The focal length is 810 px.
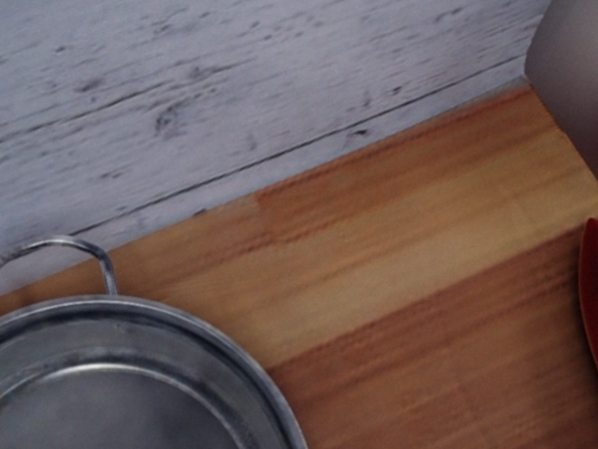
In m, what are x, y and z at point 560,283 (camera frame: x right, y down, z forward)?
(0.075, 0.017, 0.238)

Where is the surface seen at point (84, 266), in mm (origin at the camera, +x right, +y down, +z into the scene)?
(-60, 12, 225)

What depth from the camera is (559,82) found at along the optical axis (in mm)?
252

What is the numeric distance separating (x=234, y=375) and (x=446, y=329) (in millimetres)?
67

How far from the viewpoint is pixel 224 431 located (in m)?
0.21

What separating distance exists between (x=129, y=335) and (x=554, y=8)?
0.15 metres

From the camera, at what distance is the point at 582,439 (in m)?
0.22

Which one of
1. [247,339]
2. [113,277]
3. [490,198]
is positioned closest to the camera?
[113,277]

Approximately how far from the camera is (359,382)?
22.1 cm

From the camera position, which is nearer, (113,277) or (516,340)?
(113,277)

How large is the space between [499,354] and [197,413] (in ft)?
0.28

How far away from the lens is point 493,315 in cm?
23.2

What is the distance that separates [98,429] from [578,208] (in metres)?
0.15

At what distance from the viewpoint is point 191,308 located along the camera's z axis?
0.734ft

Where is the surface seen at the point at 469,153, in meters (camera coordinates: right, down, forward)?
(0.053, -0.022, 0.252)

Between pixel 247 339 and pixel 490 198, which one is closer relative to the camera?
pixel 247 339

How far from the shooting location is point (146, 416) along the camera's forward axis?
0.21m

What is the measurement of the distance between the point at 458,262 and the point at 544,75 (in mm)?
69

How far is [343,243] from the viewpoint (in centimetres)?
23.6

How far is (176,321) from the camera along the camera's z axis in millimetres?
191

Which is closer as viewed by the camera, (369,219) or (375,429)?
(375,429)

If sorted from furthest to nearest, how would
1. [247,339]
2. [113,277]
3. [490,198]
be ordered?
[490,198] → [247,339] → [113,277]

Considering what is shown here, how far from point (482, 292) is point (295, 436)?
0.08 metres
